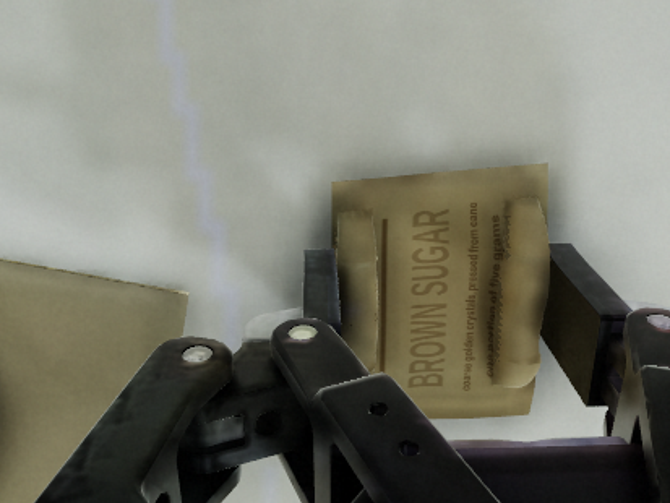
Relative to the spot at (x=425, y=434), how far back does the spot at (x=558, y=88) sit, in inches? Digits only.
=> 2.8
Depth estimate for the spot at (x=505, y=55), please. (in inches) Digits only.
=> 6.2
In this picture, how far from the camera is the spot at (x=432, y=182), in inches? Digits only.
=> 6.4
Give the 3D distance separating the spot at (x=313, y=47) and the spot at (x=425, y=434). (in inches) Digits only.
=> 3.9
